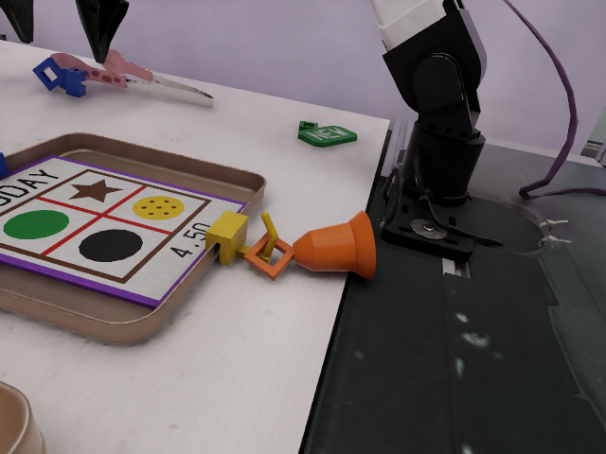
> distance camera the sign at (334, 136)
A. 805 millimeters
B. 492 millimeters
C. 300 millimeters
B
> For this photo, is the brown tin lid at (107, 326) or the hook at (230, 243) closer to the camera?
A. the brown tin lid
B. the hook
A
> Let me know the depth of the blue connector at (73, 77).
A. 491 millimeters
B. 758 millimeters
C. 318 millimeters
A
> Q: distance between the blue connector at (73, 77) and the hook at (230, 243)?
A. 142 millimeters
B. 645 millimeters
C. 235 millimeters
D. 390 millimeters
D
> In terms of distance from the camera, does the surface at (436, 202) exceed the surface at (44, 248)?
A. Yes
B. No
A
> how far between the brown tin lid at (107, 326) and the surface at (436, 202)
A. 280 millimeters
B. 165 millimeters
A
